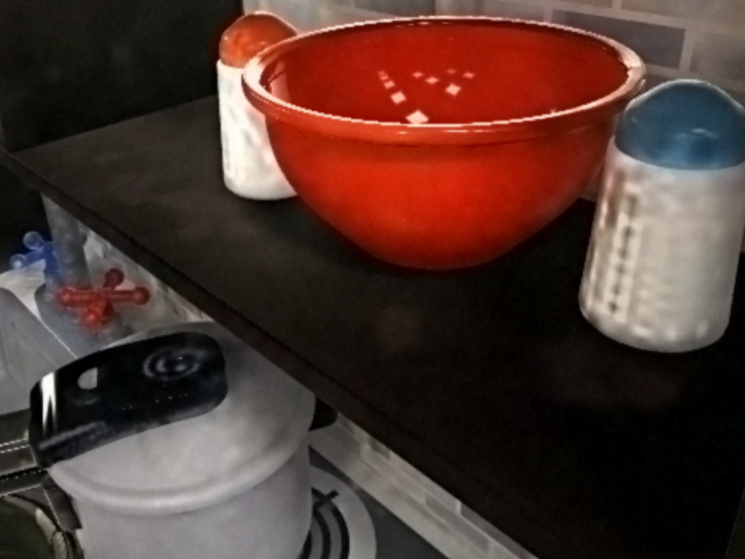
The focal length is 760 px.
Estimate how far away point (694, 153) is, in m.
0.159
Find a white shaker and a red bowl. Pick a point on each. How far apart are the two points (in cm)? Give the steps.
White shaker: at (663, 302), depth ≈ 17.4 cm
Red bowl: at (443, 129), depth ≈ 16.6 cm
Offset in the image plane ≈ 6.4 cm
Depth offset = 17.4 - 16.6 = 0.8 cm
Straight-line distance = √(offset in the image plane² + depth offset²) = √(6.4² + 0.8²) = 6.4 cm
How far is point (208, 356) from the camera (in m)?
0.354
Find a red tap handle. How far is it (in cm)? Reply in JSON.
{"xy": [89, 319], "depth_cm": 46.9}
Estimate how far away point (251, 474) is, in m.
0.315
